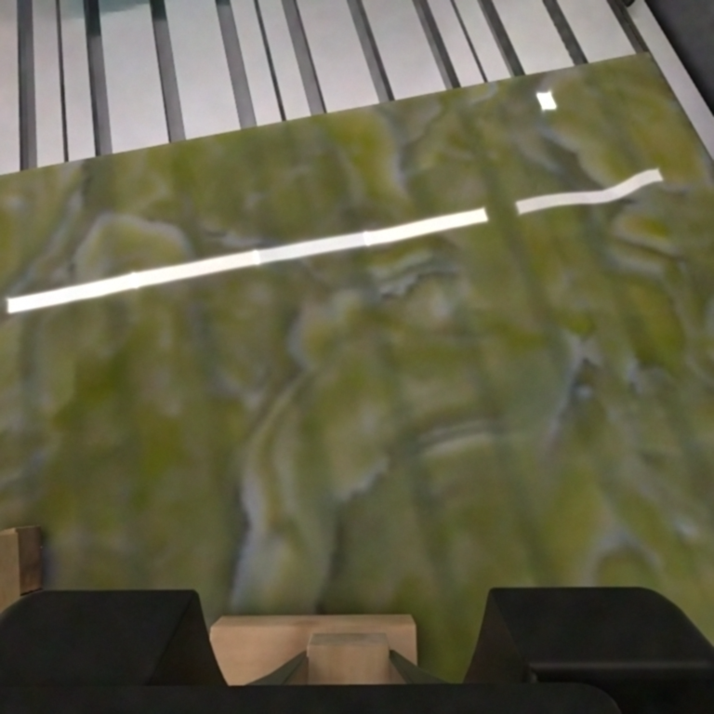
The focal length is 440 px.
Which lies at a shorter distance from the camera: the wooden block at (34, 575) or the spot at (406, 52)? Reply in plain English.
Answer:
The wooden block at (34, 575), it seems.
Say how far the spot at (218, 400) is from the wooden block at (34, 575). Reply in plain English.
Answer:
9.6 centimetres or so.
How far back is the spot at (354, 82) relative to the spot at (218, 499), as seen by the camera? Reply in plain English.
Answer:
7.0 centimetres more distance.
